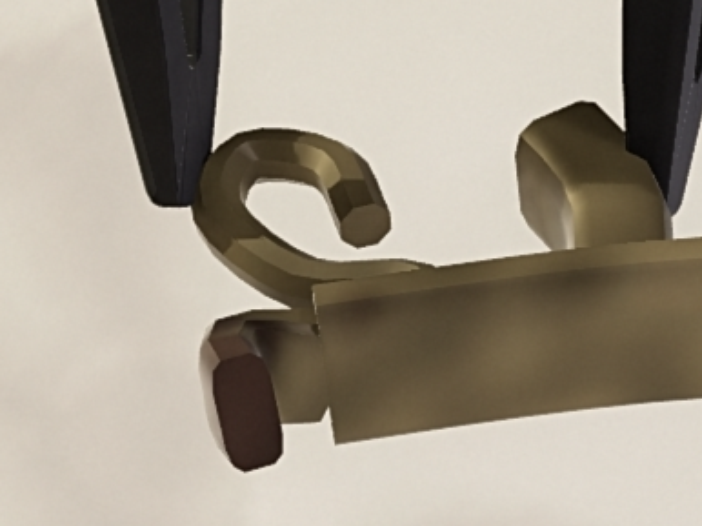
What depth does the camera see the brass hook seen at <539, 312> at in inches? Number only.
20.7
Camera distance of point <228, 226> in inches? Number only.
21.8
Find out if point <228, 215> is farther than 9 inches from the camera
Yes
Tell me how far into the scene point <601, 288> sits, measured from the camera. Measure in inches. Number only.
20.7
Give the 3D distance separating the brass hook seen at <539, 312> and point <362, 328>. Measure in inches. Number only.
0.7
Please give distance of point <228, 226> from point <275, 370>. Measure in inches. Number only.
1.3
From the camera, how far is point <653, 24> in inches? Number only.
21.2
